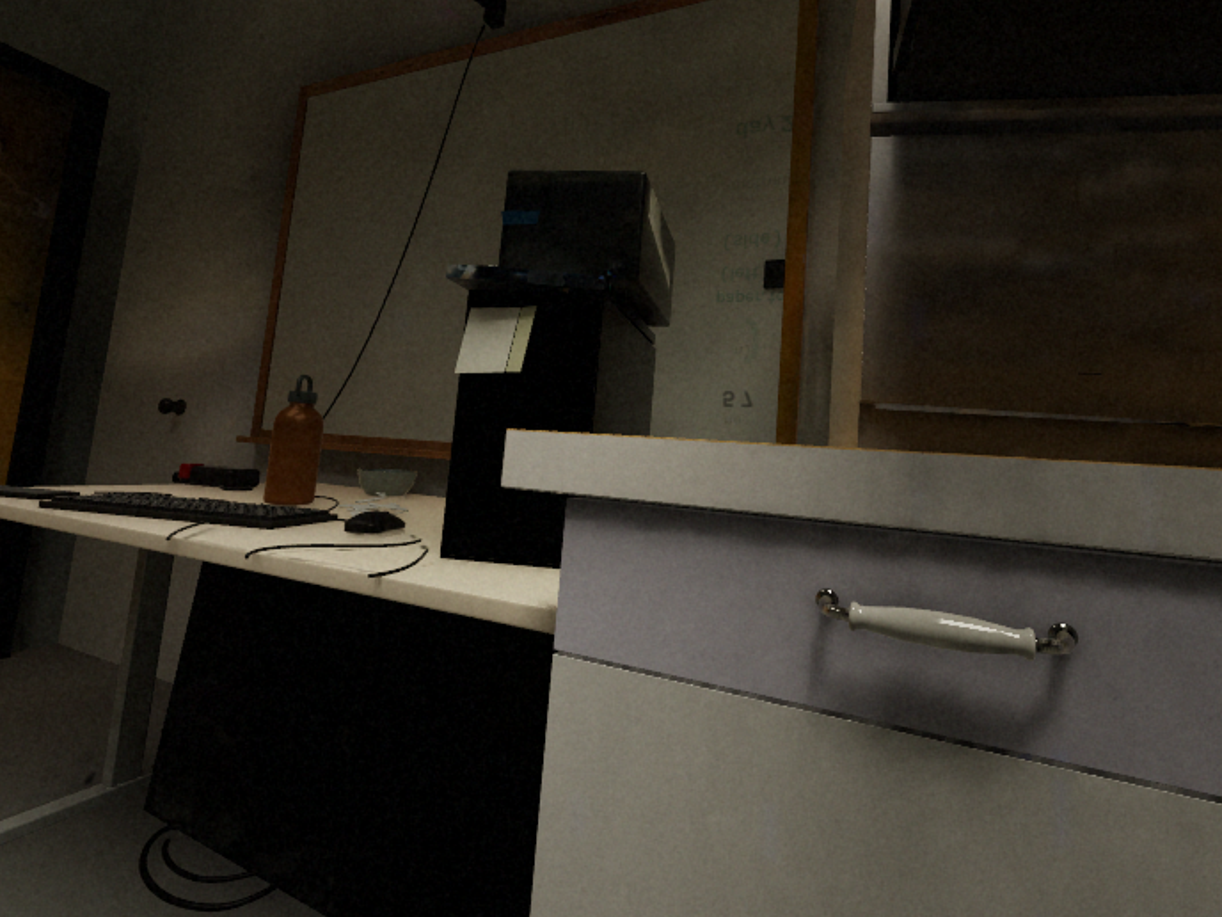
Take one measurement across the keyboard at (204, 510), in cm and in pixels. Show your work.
Actual size ≈ 46.8 cm
Edges: (51, 497), (328, 522)
Size in the image = √((328 − 51)² + (522 − 497)²) = 278 px
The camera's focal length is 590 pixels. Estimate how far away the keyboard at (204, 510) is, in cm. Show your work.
Distance from the camera = focal length × actual size ÷ size in the image = 590 × 46.8 ÷ 278 = 99.3 cm
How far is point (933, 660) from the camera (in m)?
0.346
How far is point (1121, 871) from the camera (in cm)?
30.3
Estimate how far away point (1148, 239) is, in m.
0.529
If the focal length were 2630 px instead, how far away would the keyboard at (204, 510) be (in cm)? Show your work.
Distance from the camera = focal length × actual size ÷ size in the image = 2630 × 46.8 ÷ 278 = 442.7 cm
